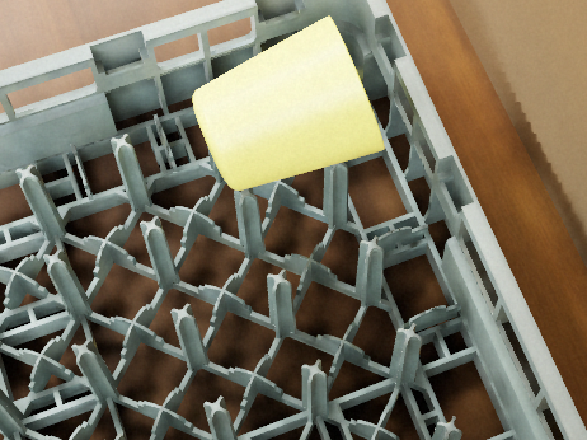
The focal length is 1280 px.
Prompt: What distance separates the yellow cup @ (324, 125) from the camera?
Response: 65.0 cm

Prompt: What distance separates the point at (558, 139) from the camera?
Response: 74.1 cm

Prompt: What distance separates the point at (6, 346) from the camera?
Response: 74.3 cm

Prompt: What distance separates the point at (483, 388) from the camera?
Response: 74.4 cm

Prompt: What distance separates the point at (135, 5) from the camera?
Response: 85.3 cm

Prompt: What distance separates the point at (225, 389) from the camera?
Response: 74.8 cm

